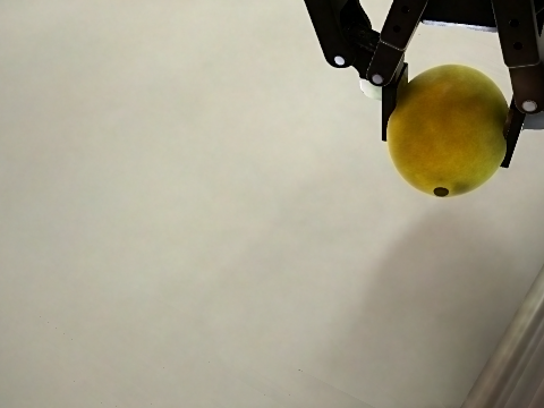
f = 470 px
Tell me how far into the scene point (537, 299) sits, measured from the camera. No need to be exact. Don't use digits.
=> Twenty-two centimetres
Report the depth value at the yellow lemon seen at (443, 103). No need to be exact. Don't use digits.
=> Twenty centimetres
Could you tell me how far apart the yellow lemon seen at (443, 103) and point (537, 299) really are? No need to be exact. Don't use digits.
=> Eleven centimetres
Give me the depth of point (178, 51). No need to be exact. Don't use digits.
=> Forty-four centimetres
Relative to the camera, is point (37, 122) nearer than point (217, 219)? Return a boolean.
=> False
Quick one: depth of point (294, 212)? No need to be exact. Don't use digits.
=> Thirty centimetres
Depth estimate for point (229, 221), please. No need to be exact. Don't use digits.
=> Thirty-one centimetres
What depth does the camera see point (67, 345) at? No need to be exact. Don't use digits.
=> Twenty-nine centimetres
